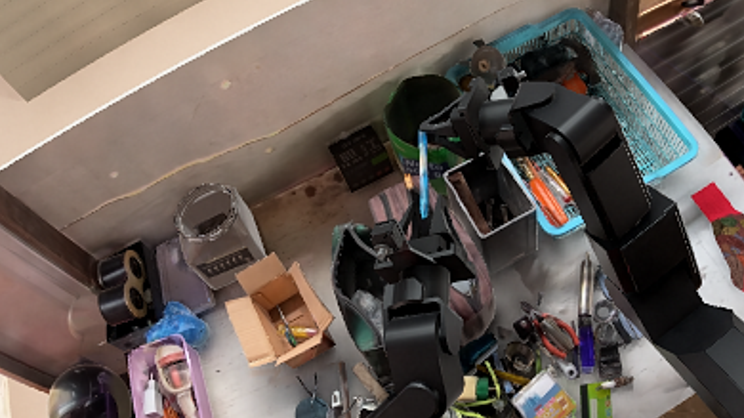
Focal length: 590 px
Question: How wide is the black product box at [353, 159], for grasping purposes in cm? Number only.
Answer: 9.3

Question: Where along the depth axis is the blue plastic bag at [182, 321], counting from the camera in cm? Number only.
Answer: 101.4

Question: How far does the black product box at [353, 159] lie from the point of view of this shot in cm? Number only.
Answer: 109.6

